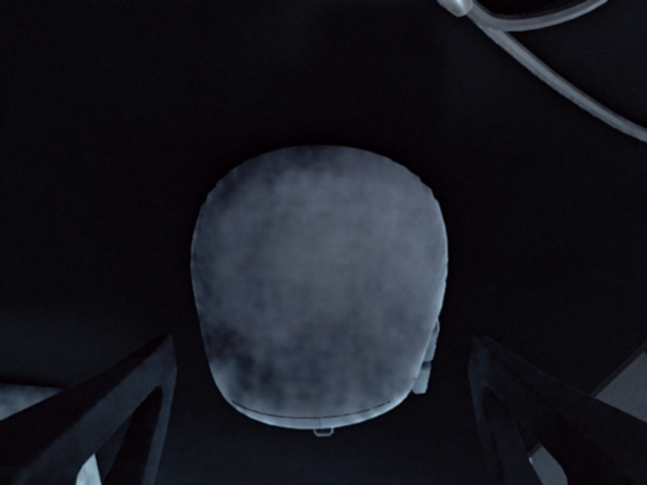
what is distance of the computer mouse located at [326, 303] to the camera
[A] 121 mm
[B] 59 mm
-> [A] 121 mm
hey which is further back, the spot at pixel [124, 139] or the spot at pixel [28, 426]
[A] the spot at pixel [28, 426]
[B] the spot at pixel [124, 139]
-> [B] the spot at pixel [124, 139]
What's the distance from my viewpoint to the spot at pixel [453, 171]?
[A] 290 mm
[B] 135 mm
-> [B] 135 mm
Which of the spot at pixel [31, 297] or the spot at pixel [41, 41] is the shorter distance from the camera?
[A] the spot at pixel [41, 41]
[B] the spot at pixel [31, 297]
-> [A] the spot at pixel [41, 41]
